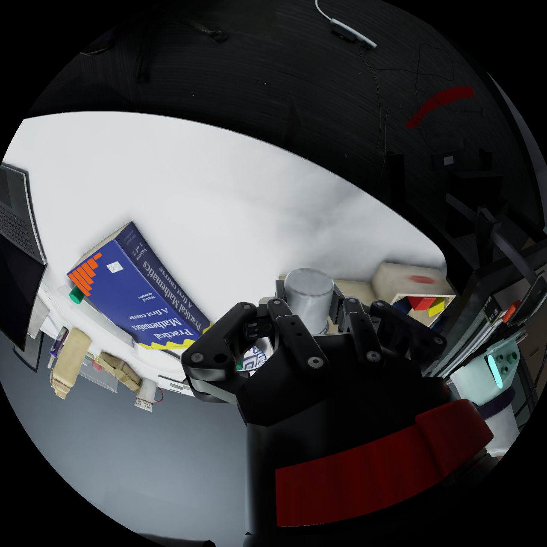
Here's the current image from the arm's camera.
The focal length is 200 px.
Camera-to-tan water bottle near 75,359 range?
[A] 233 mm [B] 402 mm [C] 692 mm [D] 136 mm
B

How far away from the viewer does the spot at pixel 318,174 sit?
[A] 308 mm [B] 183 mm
B

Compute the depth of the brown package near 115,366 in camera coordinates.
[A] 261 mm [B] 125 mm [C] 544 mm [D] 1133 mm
C

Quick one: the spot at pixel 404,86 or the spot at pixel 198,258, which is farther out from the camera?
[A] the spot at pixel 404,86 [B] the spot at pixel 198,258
A

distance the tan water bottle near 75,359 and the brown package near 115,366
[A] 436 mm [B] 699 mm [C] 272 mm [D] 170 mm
D

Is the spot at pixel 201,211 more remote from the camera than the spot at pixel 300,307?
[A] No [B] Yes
B

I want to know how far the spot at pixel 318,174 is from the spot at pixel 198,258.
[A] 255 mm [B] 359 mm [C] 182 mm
C

